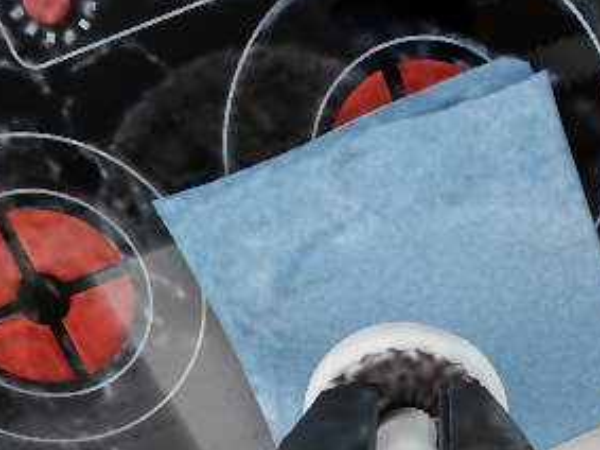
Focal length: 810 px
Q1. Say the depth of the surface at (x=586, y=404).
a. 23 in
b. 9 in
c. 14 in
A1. b

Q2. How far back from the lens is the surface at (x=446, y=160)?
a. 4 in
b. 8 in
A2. b

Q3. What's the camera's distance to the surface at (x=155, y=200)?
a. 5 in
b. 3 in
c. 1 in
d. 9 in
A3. d

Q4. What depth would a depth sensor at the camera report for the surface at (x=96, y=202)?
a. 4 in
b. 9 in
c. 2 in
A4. b

